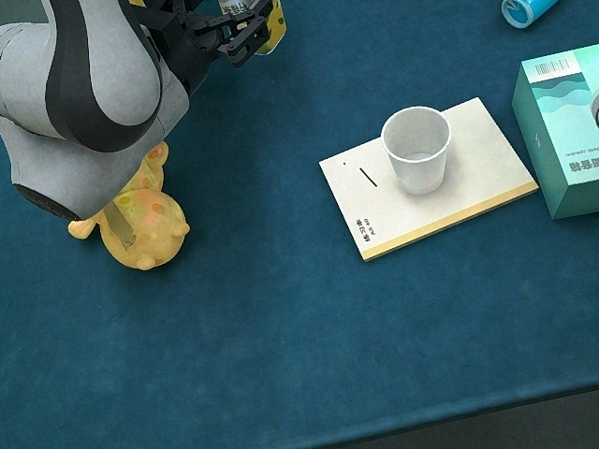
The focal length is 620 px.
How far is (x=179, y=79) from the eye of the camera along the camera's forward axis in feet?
2.090

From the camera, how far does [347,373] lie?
0.628 meters

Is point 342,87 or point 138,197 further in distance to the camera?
point 342,87

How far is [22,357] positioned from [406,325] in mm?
440

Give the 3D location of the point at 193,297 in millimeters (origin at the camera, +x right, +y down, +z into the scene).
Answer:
(-121, 84, 709)

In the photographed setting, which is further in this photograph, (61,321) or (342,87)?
(342,87)

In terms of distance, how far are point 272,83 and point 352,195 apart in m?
0.225

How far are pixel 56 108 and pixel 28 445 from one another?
39.2 centimetres

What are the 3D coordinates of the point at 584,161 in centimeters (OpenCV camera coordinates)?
(27.4, -6.1, 59.8)

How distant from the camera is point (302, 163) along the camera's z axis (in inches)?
30.31

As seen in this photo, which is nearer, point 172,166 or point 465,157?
point 465,157

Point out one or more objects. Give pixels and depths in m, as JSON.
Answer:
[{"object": "cream notebook", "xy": [479, 181], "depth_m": 0.694}, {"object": "white cup", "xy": [419, 152], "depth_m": 0.721}]

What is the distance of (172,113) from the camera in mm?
633

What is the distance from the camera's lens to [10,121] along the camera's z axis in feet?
1.742

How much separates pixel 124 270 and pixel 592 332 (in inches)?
20.36

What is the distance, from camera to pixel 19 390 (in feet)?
2.294

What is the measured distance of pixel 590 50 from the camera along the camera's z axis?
0.661 meters

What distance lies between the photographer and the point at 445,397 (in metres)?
0.596
